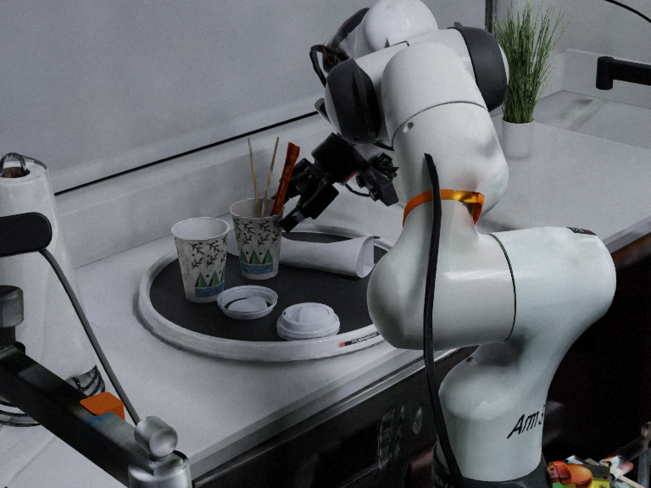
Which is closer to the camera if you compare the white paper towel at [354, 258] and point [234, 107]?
the white paper towel at [354, 258]

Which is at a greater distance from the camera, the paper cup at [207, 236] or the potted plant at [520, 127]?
the potted plant

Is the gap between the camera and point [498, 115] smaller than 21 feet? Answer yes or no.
yes

